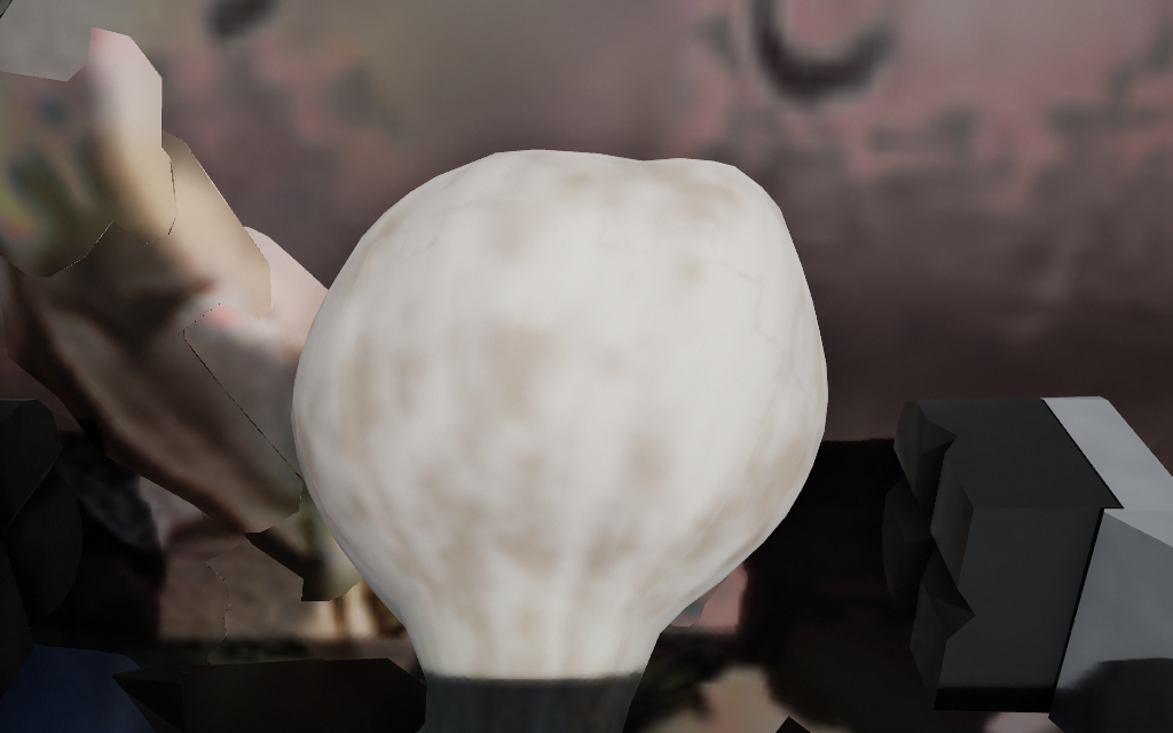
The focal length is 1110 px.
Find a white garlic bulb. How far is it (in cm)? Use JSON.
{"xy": [530, 533], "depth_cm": 8.0}
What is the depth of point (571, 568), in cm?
8.3
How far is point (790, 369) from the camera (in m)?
0.08
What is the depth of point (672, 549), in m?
0.08
